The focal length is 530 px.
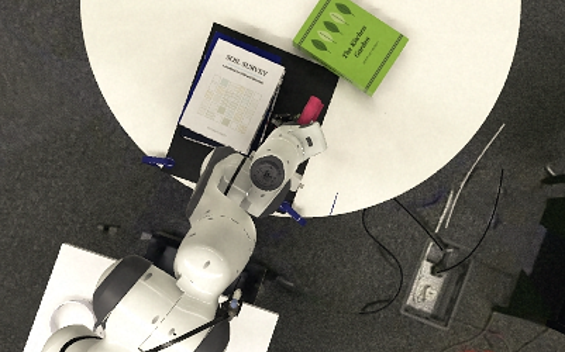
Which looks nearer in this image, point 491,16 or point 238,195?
point 238,195

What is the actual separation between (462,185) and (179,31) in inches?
51.28

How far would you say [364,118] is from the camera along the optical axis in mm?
1429

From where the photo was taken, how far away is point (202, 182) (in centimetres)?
98.0

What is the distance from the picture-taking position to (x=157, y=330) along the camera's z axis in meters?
0.76

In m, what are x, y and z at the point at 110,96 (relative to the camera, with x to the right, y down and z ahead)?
(-0.461, -0.213, 1.453)

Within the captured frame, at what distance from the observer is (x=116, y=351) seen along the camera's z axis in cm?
77.7

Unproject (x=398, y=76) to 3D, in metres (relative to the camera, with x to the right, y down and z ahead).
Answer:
(0.314, -0.269, 1.435)

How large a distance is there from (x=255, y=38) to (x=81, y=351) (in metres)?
0.90

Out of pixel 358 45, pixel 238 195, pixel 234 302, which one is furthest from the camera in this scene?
pixel 358 45

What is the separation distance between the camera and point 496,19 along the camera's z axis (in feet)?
4.72

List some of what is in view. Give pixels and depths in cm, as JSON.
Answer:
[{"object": "white book", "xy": [226, 120], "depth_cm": 131.9}, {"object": "green book", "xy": [351, 51], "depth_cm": 139.7}]

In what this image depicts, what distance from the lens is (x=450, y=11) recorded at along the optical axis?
1.44 meters

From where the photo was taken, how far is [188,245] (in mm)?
804

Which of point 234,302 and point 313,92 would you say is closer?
point 234,302

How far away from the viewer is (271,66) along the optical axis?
1323 mm

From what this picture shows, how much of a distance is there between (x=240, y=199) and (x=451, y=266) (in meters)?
1.33

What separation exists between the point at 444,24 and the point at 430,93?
0.638ft
